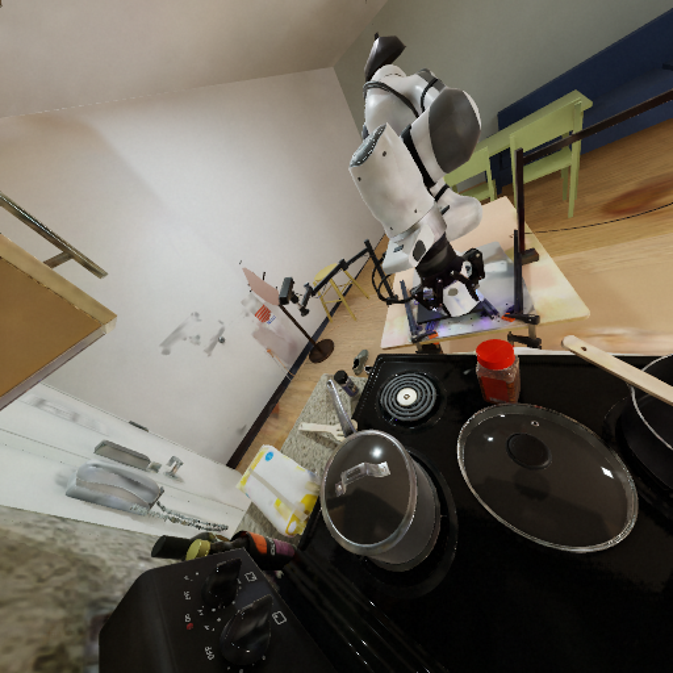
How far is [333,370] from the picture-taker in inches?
89.31

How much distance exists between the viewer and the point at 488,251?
106.9 centimetres

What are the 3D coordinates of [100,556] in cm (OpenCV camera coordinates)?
(-40.1, 37.5, 36.3)

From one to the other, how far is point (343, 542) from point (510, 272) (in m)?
1.094

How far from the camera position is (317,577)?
1.308ft

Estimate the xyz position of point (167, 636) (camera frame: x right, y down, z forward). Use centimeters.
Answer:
(-16.9, 30.1, 21.4)

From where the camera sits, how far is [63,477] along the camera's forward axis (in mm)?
539

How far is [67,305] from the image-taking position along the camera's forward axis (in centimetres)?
24.3

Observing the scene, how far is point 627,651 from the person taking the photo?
0.753 ft

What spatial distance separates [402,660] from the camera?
290 mm

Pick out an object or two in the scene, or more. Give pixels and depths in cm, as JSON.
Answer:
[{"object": "stove knob", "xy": [254, 632], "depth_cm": 22.6}, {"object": "wooden spoon", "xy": [609, 364], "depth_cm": 30.0}, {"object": "cabinet", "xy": [20, 259], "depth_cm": 22.2}]

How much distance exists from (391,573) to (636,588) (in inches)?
12.16

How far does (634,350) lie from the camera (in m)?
1.101

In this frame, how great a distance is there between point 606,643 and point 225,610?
1.424 ft

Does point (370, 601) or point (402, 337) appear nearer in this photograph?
point (370, 601)

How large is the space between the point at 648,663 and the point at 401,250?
0.542 meters

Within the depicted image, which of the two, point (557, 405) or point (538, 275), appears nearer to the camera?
point (557, 405)
